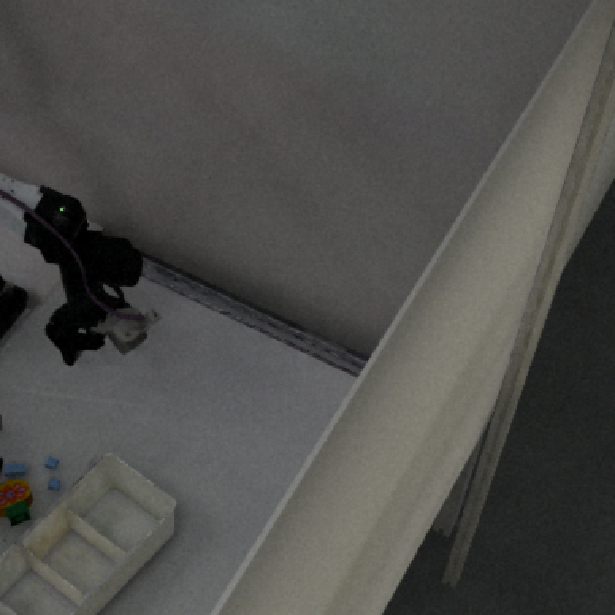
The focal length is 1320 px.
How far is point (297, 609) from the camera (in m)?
1.301
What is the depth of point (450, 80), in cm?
170.7
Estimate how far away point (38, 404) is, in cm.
214.4
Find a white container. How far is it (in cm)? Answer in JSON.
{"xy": [119, 527], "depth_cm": 203.3}
